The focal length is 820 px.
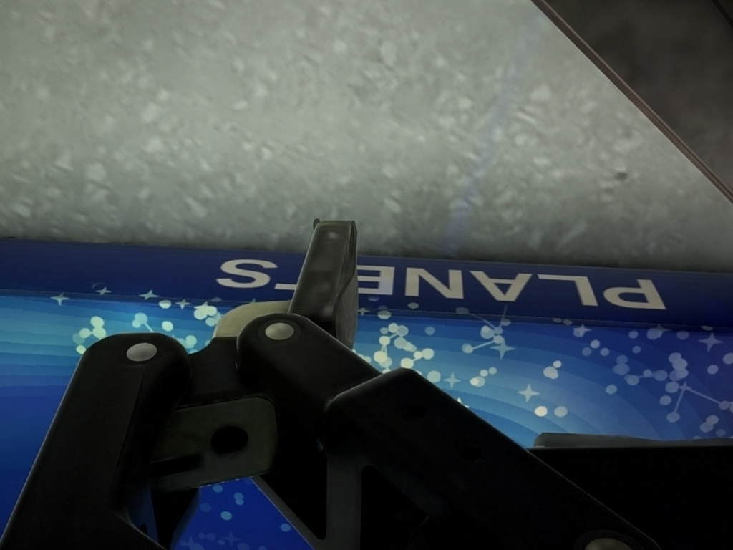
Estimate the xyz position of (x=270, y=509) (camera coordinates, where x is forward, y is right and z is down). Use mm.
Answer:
(220, -26, 63)

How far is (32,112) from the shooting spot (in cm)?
21.1

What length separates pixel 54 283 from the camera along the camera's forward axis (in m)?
0.20

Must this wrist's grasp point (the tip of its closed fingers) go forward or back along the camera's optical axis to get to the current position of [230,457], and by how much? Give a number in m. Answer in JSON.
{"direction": "back", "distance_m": 0.054}

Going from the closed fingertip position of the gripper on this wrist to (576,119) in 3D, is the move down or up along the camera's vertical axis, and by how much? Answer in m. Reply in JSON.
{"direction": "up", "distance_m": 0.032}

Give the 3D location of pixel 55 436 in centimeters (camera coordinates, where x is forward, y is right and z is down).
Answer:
(9.5, -3.6, 1.9)

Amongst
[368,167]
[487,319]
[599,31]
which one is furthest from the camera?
[599,31]

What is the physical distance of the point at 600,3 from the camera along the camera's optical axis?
901mm

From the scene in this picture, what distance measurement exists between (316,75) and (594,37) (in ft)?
2.61

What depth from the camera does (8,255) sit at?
214 millimetres

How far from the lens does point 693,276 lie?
0.21 meters

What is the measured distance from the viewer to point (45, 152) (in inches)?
8.48

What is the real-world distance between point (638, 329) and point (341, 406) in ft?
0.37

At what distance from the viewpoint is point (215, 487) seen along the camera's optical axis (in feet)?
0.71

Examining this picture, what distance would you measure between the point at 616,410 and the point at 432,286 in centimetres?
5.3

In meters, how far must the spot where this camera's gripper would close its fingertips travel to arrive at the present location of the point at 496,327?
0.03

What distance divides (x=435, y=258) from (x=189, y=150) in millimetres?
71

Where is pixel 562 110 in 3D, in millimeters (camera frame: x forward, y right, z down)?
(201, 48, -40)

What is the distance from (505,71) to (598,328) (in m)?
0.07

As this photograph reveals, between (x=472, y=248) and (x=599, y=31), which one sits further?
(x=599, y=31)

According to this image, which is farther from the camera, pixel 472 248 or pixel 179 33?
pixel 472 248

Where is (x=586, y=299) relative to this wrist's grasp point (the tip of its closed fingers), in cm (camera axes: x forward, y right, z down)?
(2.8, 1.3, 1.2)

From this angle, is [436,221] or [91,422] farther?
[436,221]

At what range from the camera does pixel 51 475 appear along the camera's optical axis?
8.9cm

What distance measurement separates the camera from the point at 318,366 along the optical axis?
0.11 m

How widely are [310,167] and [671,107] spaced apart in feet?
2.75

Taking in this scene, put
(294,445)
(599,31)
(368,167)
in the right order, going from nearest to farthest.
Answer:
(294,445), (368,167), (599,31)
